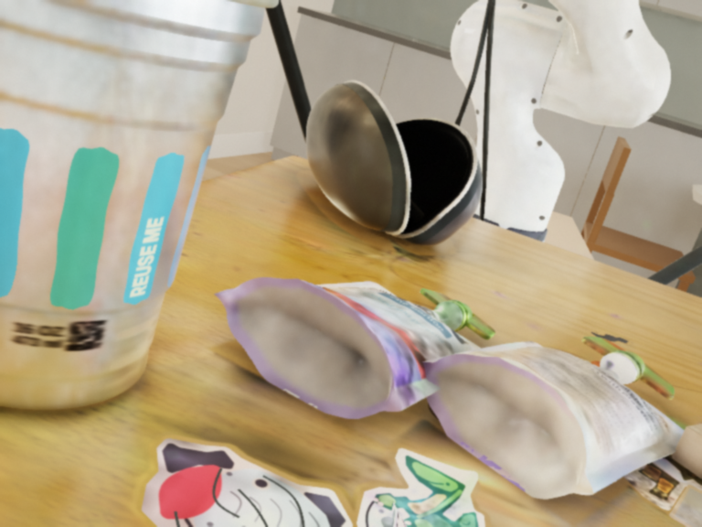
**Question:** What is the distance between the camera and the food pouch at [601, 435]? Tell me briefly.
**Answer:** About 0.255 metres from the camera.

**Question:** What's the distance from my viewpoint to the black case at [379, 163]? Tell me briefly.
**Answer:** Maybe 0.439 metres.

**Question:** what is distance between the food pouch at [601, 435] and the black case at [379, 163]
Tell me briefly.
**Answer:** It's about 0.226 metres.

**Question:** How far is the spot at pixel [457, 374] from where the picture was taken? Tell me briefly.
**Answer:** Roughly 0.274 metres.

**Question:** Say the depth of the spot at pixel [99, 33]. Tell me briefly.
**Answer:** 0.175 metres, roughly.

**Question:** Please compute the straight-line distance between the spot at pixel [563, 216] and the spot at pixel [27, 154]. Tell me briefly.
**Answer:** It's about 1.919 metres.

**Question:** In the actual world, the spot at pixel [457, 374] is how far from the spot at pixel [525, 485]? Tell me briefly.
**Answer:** They're about 0.044 metres apart.

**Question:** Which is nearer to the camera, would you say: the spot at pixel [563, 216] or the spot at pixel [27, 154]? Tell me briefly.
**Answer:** Going with the spot at pixel [27, 154].

